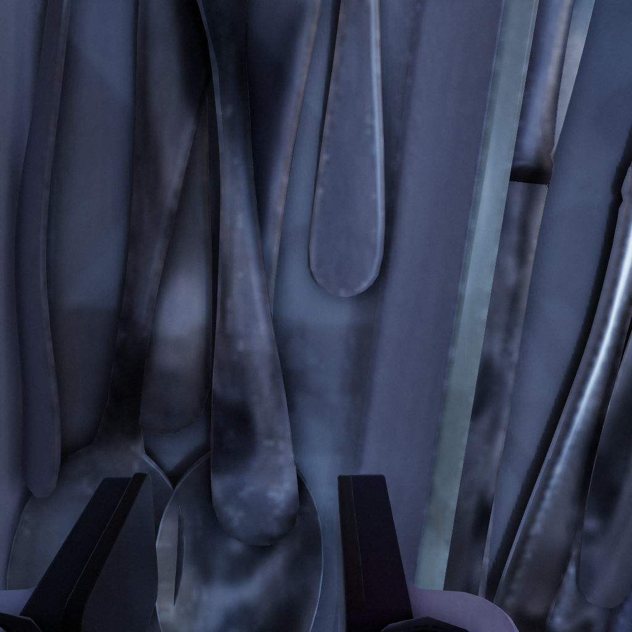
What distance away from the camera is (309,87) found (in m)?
0.156

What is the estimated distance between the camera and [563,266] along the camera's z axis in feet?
0.556

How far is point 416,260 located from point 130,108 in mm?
66

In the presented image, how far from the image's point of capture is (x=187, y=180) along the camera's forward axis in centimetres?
15.5

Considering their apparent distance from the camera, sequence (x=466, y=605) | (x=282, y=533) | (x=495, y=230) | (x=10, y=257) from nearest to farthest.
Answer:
(x=466, y=605) < (x=495, y=230) < (x=10, y=257) < (x=282, y=533)

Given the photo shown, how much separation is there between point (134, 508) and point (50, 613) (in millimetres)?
24

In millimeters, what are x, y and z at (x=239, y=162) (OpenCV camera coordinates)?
(-15, -30, 147)

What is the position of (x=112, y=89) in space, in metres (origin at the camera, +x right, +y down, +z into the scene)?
(-0.041, -0.046, 0.153)

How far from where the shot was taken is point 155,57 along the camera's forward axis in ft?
0.478

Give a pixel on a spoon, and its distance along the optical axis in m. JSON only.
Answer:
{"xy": [239, 440], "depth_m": 0.161}

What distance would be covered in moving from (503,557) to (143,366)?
0.327 ft

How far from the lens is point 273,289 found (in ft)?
0.525

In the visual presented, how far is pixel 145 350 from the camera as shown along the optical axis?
15.8 centimetres

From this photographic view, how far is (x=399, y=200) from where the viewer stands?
0.519 ft

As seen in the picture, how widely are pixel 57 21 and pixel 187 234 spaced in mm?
46

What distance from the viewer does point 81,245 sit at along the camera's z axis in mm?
159

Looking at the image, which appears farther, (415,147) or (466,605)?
(415,147)

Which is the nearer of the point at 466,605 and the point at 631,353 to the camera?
the point at 466,605
